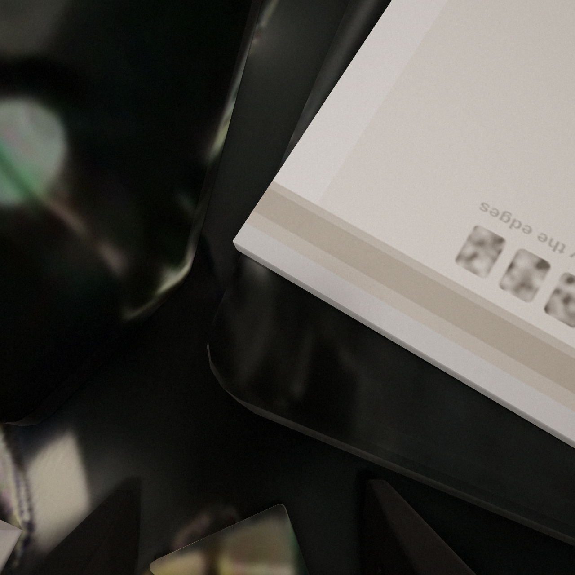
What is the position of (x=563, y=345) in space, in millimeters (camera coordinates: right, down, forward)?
(44, 9, 97)

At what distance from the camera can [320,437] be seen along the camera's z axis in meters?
0.109

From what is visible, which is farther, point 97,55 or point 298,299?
point 97,55

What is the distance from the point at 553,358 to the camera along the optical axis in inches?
3.82

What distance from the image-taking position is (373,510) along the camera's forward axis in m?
0.100

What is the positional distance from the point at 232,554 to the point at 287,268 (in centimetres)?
5.1

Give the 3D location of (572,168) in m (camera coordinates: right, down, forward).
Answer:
(0.049, -0.020, 0.104)

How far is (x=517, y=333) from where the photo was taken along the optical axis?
0.323 feet

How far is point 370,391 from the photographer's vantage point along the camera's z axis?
103 mm

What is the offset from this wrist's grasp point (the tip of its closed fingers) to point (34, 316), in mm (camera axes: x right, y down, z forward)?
(-41, -34, 7)

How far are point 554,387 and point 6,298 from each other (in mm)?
99

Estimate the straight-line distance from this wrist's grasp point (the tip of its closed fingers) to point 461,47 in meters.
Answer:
0.092

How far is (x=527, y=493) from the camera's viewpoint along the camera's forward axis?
9.7cm

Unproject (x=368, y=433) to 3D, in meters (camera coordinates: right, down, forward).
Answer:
(0.013, 0.024, 0.101)

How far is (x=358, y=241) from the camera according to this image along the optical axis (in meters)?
0.104

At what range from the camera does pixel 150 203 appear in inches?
4.80

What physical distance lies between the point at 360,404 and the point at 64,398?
0.058 metres

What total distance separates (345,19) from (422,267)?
0.059 m

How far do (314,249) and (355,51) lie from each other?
0.046 meters

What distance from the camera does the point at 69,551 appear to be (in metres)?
0.083

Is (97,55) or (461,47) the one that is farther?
(97,55)

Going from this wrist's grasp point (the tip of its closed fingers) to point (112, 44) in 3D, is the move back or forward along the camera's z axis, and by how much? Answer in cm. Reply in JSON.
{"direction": "forward", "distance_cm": 2.4}

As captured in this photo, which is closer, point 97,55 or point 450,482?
point 450,482

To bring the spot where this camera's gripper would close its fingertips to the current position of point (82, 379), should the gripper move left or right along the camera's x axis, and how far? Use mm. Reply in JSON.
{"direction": "left", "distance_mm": 33}
